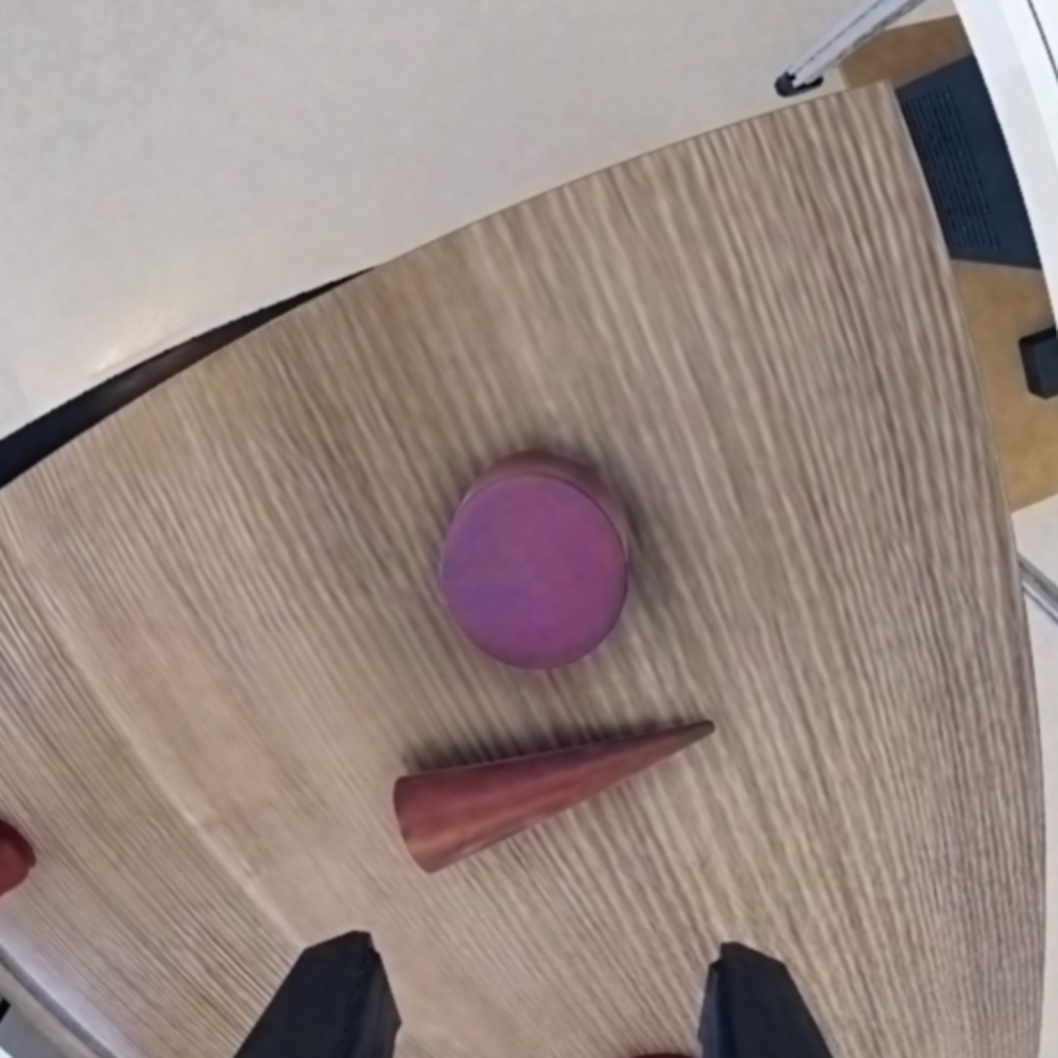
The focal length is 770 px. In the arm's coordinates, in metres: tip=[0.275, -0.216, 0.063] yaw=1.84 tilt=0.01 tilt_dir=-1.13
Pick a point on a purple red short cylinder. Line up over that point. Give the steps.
Purple red short cylinder: at (526, 587)
Where the gripper would land: (566, 725)
Offset right in the image ≈ -0.006 m
Offset up in the image ≈ 0.044 m
Image right, in the arm's axes = (cos(yaw), sin(yaw)) = (cos(1.84), sin(1.84)) = (-0.266, 0.964)
Image up, in the arm's axes = (-sin(yaw), cos(yaw)) = (-0.964, -0.266)
Move = offset right × image right + offset up × image up = -0.006 × (-0.266, 0.964) + 0.044 × (-0.964, -0.266) = (-0.041, -0.017) m
New position = tip + move = (0.275, -0.216) + (-0.041, -0.017) = (0.234, -0.233) m
Length of the move = √((-0.041)² + (-0.017)²) = 0.044 m
Already lined up (within 0.02 m)? 0.044 ≥ 0.02, so no
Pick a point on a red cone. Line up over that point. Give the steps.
Red cone: at (436, 836)
Where the gripper would land: (566, 725)
Offset right in the image ≈ -0.030 m
Offset up in the image ≈ -0.017 m
Image right, in the arm's axes = (cos(yaw), sin(yaw)) = (cos(1.84), sin(1.84)) = (-0.266, 0.964)
Image up, in the arm's axes = (-sin(yaw), cos(yaw)) = (-0.964, -0.266)
Move = offset right × image right + offset up × image up = -0.030 × (-0.266, 0.964) + (-0.017) × (-0.964, -0.266) = (0.024, -0.024) m
New position = tip + move = (0.275, -0.216) + (0.024, -0.024) = (0.299, -0.240) m
Length of the move = √(0.024² + (-0.024)²) = 0.034 m
Already lined up (within 0.02 m)? 0.034 ≥ 0.02, so no
